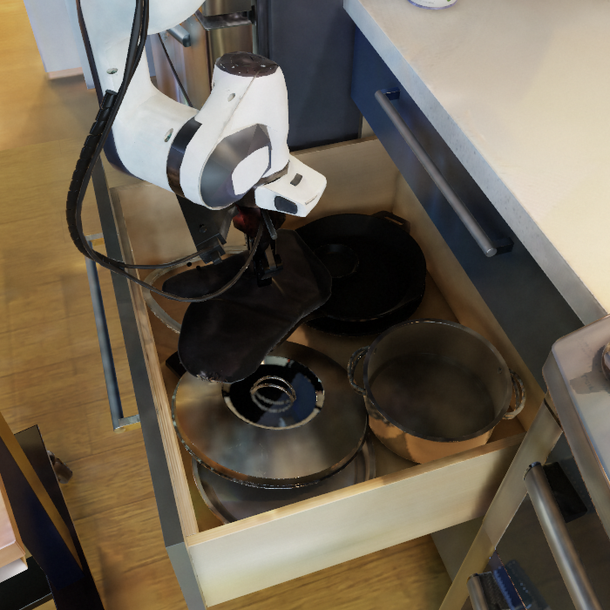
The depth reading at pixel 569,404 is 56.5 centimetres.
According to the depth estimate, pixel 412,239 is 125.4 centimetres from the camera.
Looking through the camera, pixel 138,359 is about 81.0 centimetres away.
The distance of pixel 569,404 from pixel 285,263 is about 61.3 centimetres.
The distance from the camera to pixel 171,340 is 115.3 centimetres.
